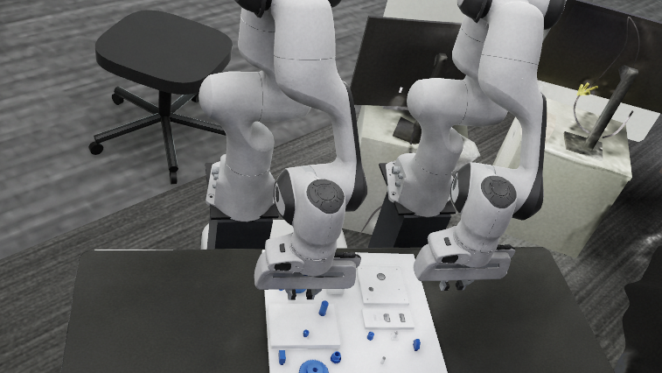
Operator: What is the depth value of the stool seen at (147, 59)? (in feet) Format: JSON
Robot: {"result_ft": 8.2}
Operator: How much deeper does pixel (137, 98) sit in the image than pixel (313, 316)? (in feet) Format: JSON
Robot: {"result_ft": 4.9}
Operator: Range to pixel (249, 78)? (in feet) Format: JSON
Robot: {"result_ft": 4.6}
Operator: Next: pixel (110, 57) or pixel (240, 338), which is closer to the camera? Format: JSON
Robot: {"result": "pixel (240, 338)"}
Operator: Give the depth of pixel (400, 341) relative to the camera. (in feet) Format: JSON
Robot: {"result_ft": 4.7}
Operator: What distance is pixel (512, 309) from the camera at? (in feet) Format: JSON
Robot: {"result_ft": 5.2}
